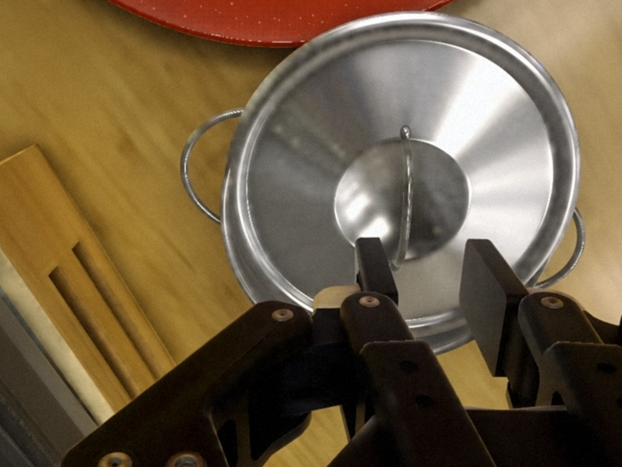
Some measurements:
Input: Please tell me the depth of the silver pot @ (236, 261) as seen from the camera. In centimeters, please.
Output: I'd say 21.9 cm.
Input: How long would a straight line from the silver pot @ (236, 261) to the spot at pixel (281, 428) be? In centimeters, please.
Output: Straight line: 10.3 cm.
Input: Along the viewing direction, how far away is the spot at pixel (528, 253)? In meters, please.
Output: 0.221 m, roughly.
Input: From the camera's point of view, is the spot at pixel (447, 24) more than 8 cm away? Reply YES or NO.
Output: YES.
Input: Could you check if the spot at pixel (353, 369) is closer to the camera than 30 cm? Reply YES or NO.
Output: YES.
